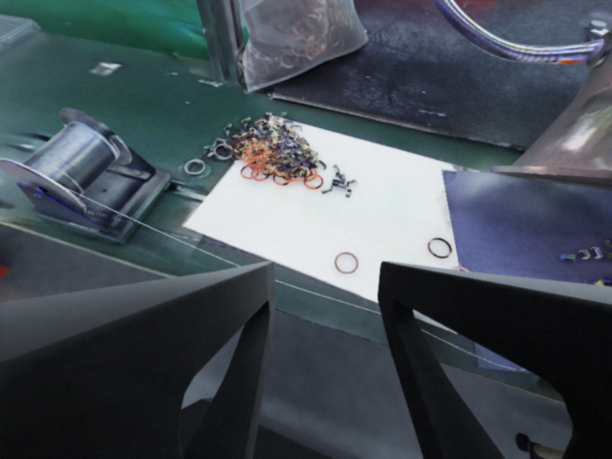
horizontal and vertical gripper correction for the metal reel at 80,146: 0.22 metres to the left; 0.04 metres up
fingertips → the thin flexible hose at 570,54: 0.30 metres
jaw tips to the metal reel at 80,146 forward along the approach axis: 0.19 metres
